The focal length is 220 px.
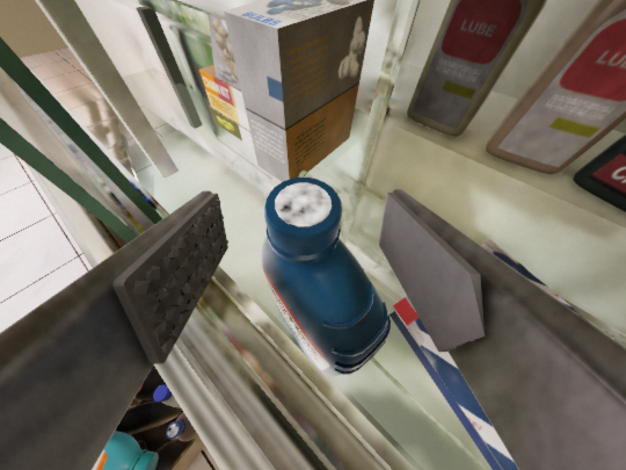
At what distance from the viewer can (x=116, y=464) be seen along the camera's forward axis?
0.396 metres

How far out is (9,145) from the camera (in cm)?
6.6

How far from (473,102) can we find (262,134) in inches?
13.35

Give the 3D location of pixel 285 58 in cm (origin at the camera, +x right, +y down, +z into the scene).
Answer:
(-3.0, -20.1, 23.8)

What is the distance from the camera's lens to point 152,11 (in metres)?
0.481

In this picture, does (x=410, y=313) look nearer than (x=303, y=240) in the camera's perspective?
No

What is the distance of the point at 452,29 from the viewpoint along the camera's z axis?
293 millimetres

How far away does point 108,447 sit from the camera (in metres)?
0.404

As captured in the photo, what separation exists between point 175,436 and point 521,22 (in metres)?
0.857

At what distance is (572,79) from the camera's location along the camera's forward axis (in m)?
0.254

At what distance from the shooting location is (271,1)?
26.6 centimetres

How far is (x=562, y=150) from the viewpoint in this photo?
308 mm

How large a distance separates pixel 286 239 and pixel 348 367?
0.087 metres

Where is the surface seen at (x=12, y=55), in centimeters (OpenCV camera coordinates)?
(-8.3, -5.0, 5.8)

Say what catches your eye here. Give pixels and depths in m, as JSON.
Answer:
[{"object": "printed box", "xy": [304, 55], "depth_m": 0.255}, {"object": "bottle", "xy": [602, 78], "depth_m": 0.242}]

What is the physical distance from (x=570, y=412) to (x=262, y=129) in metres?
0.382

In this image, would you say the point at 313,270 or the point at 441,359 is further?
the point at 441,359

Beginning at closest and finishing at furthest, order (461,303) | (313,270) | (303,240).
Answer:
(461,303), (303,240), (313,270)
